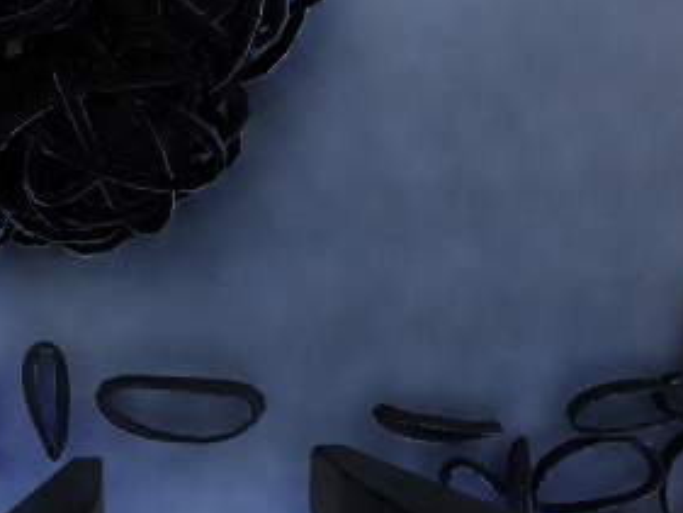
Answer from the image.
The loose bands at x=516, y=502 have a depth from the camera of 13.6cm.
A straight line from point x=380, y=156 to the small rubber ring at x=258, y=402 would be 4.0cm long.
The z-distance from the camera to the small rubber ring at x=258, y=402 is 12.3cm.
The distance between the lens and point x=601, y=324 is 13.9cm.
The distance from the camera to point x=501, y=309 comes out to 13.4cm.
Comparing point x=380, y=156 and point x=6, y=166, the smaller distance from the camera belongs to point x=6, y=166.
